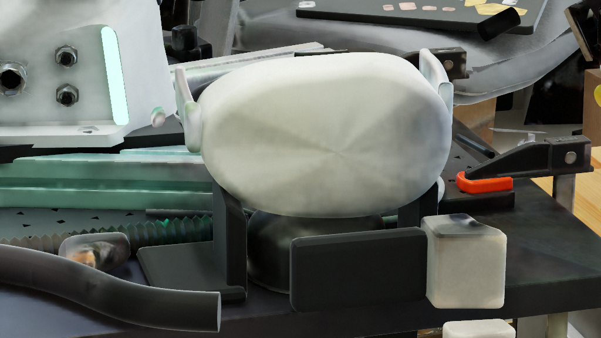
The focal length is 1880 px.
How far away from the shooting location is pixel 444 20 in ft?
8.723

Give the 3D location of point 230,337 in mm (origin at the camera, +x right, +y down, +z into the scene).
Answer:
(-46, 111, 1240)

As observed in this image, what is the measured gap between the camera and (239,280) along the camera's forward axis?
125.9 centimetres

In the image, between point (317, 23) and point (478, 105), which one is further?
point (478, 105)

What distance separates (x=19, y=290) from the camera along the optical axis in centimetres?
127.9

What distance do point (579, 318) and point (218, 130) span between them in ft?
2.201

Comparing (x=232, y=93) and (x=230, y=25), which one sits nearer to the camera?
(x=232, y=93)

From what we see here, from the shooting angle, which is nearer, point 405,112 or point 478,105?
point 405,112

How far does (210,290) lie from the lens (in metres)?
1.251

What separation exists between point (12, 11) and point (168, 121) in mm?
145

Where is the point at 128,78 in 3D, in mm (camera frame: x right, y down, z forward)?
(-128, -67, 1397)

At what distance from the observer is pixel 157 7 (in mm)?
1432

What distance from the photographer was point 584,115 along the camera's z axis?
350.1 centimetres

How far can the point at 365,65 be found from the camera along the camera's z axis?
123.5 centimetres

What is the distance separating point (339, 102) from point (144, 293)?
17.7cm

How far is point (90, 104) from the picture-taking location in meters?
1.397

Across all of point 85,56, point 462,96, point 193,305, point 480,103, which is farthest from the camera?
point 480,103

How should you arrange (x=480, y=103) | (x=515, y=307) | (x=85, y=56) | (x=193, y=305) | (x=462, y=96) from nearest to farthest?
(x=193, y=305)
(x=515, y=307)
(x=85, y=56)
(x=462, y=96)
(x=480, y=103)

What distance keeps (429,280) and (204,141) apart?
0.177 meters

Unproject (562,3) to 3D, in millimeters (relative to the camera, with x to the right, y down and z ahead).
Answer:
(398, -251, 2850)

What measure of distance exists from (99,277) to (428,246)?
219 mm

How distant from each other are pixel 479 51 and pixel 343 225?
139.4 centimetres

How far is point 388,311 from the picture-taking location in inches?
49.90
